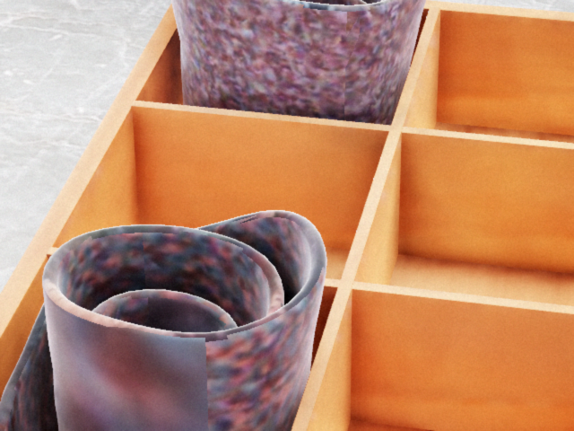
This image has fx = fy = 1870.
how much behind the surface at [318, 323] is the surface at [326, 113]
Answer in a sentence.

The extra depth of the surface at [326, 113] over the surface at [318, 323] is 0.077 m.

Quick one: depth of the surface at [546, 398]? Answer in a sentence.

The z-distance from the camera to the surface at [546, 398] is 0.496 m.

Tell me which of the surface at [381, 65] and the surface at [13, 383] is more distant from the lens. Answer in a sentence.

From the camera's viewpoint, the farther of the surface at [381, 65] and the surface at [13, 383] is the surface at [381, 65].

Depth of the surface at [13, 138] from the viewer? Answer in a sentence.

The surface at [13, 138] is at a depth of 0.655 m.

